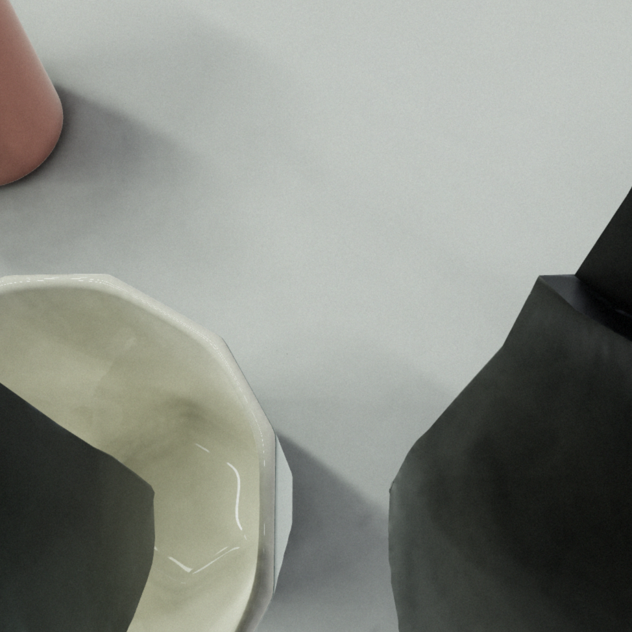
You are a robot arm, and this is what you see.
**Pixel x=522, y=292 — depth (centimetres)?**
It's roughly 21.9 centimeters from the lens.

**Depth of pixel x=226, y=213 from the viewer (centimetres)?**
The depth is 23.2 centimeters.

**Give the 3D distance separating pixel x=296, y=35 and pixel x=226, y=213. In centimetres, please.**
Estimated: 9.4 centimeters.

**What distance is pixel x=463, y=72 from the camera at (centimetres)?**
Roughly 24.8 centimeters from the viewpoint.

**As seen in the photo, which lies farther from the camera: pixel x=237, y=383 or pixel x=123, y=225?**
Probably pixel x=123, y=225.

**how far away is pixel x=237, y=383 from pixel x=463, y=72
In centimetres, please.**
Around 20.8 centimeters, point to point.

